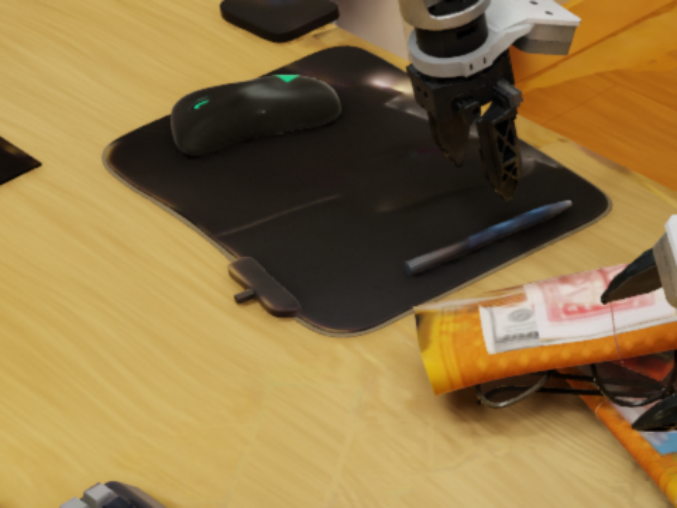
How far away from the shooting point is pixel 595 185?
1.682 metres

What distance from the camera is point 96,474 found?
4.782 feet

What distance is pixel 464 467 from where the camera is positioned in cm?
142.5

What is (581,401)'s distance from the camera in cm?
146.9

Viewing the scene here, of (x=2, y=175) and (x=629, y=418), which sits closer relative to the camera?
(x=629, y=418)

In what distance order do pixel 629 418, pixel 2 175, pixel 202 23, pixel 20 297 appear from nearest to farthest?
1. pixel 629 418
2. pixel 20 297
3. pixel 2 175
4. pixel 202 23

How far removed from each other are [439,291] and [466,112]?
135mm

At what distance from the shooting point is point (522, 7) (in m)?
1.551

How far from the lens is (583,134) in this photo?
10.609 feet

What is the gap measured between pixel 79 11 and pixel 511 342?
2.350 ft

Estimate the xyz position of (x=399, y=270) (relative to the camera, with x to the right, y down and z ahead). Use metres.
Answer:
(0.044, 0.012, 1.610)

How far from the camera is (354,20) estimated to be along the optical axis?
300.5 centimetres

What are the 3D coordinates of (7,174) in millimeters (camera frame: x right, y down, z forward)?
(-259, -62, 1778)

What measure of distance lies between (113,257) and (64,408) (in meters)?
0.180

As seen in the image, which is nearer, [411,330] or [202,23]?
[411,330]

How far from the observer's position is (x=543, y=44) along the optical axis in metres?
1.550

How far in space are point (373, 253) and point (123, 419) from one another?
9.36 inches
